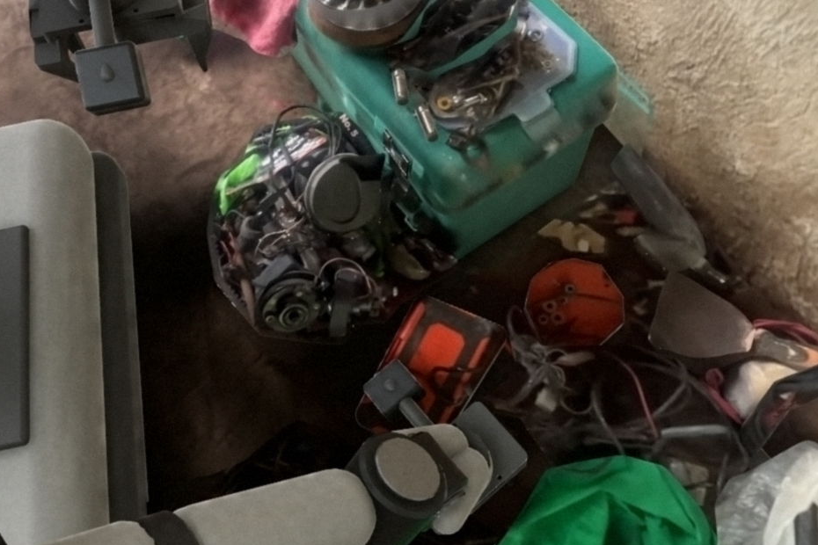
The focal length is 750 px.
how wide the flared grey blade is (centimetres)? Use a full sentence. A grasp on the flared grey blade requires a jaw opening of about 9.6 cm.
What is the distance between the flared grey blade at (726, 331) and the translucent parts tray at (522, 90), measured point to point (centimetres)? Use a full sentence. The real-world distance between the flared grey blade at (726, 331) and the translucent parts tray at (522, 90) is approximately 31.2 cm.
How far into the scene is the flared grey blade, counting from the camera (centimetres)? Use a full sentence. The z-distance from the camera to the flared grey blade is 73.7 cm.
